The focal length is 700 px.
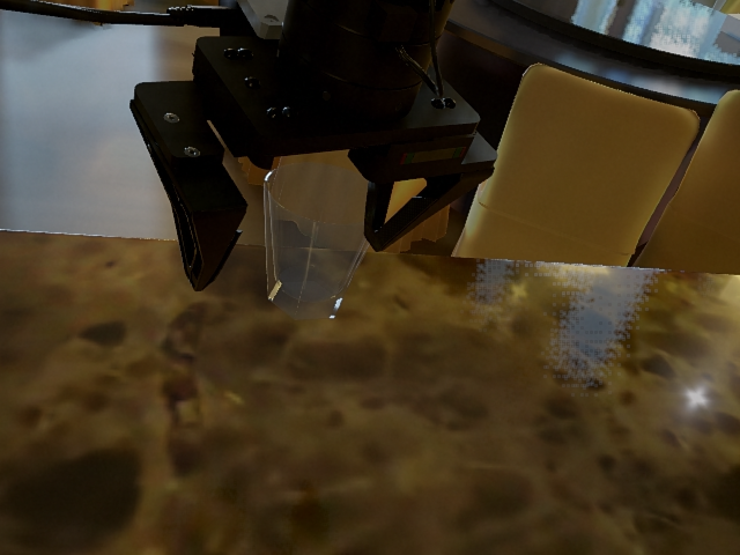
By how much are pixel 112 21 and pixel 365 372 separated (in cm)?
25.1

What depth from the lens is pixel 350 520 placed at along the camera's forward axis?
0.354 meters

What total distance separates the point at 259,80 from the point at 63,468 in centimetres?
21.9

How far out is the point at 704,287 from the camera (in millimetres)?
624

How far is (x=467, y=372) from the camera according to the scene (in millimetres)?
465

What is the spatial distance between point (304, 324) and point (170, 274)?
10.1cm

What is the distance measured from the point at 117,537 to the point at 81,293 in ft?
0.600

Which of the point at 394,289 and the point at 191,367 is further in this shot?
the point at 394,289

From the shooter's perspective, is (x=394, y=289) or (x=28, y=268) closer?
(x=28, y=268)

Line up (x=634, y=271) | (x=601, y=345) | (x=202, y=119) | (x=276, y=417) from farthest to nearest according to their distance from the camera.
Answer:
(x=634, y=271) > (x=601, y=345) > (x=276, y=417) > (x=202, y=119)

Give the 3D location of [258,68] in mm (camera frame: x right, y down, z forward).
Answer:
(-42, -78, 262)

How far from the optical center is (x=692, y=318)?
57.7 centimetres

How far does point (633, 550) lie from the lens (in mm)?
375

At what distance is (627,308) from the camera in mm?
570

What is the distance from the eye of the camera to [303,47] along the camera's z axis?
0.804 feet

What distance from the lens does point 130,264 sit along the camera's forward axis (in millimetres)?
485

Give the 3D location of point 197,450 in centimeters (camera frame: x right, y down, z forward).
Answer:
(-9.2, 9.2, 37.0)
